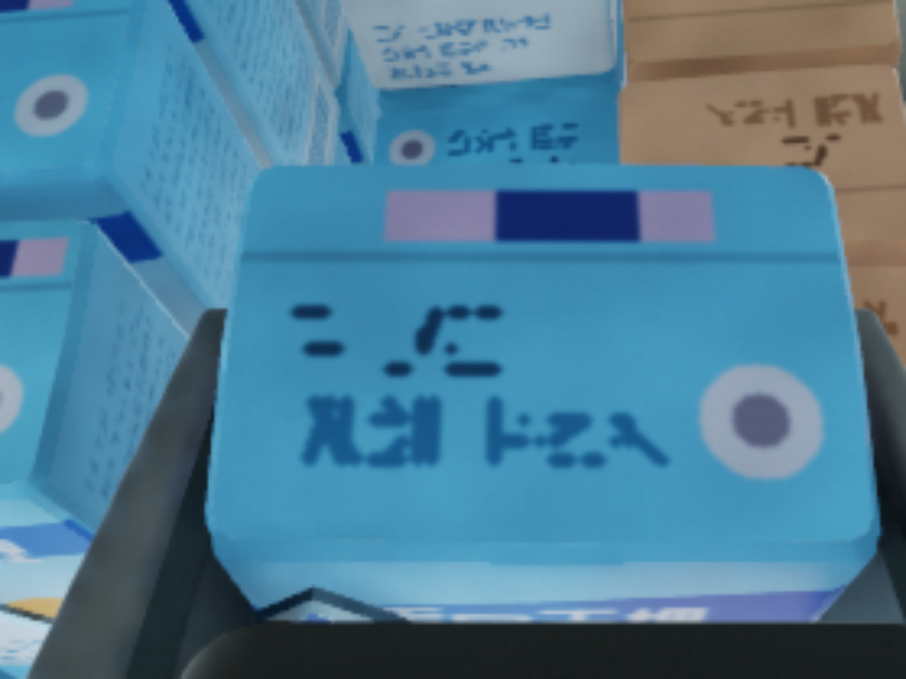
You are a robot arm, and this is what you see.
Query: Would the hand remain short of the tan drink carton at (709, 14) following a 0.08 m forward move along its axis?
Result: yes
Query: Say whether the tan drink carton at (709, 14) is left of the gripper.
Result: no
